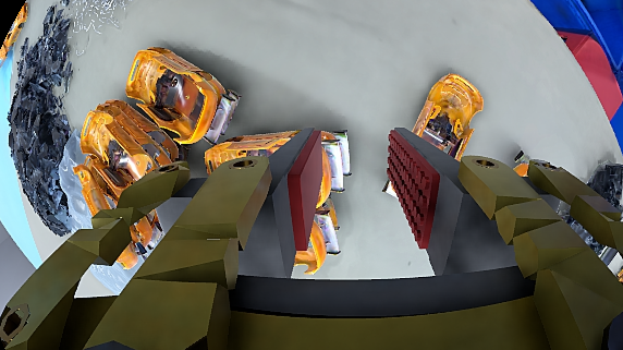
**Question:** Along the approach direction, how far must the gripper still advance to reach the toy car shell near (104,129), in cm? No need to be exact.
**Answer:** 8 cm forward.

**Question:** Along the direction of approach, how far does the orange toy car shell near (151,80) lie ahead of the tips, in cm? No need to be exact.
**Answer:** About 11 cm.

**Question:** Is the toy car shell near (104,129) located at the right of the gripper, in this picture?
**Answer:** No

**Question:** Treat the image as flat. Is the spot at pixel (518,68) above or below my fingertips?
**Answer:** Above.

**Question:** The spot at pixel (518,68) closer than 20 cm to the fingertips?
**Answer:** No

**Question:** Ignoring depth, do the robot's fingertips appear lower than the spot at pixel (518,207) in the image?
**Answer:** No.

